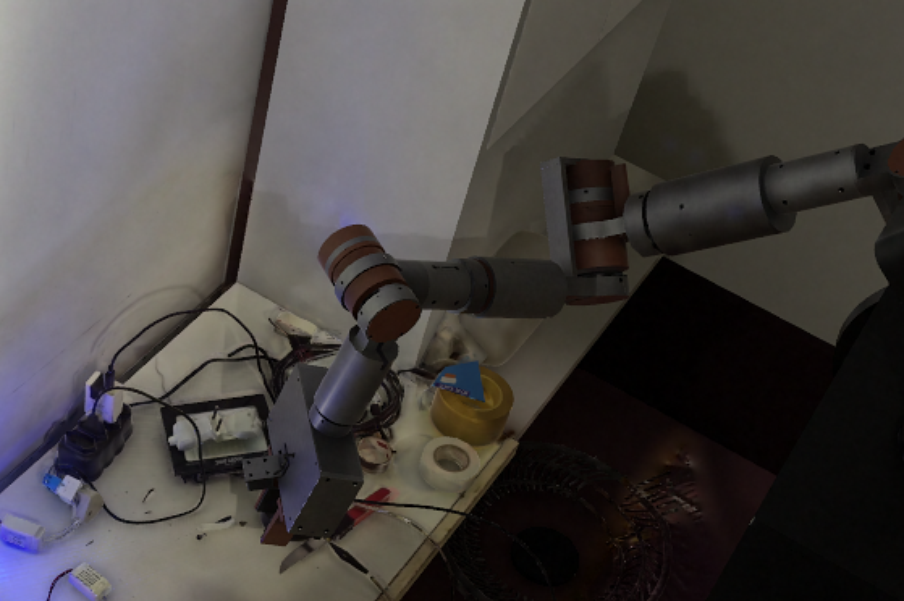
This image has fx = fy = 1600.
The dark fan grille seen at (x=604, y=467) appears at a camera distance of 2.2 metres.
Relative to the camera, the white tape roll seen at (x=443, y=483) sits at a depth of 1.8 metres.
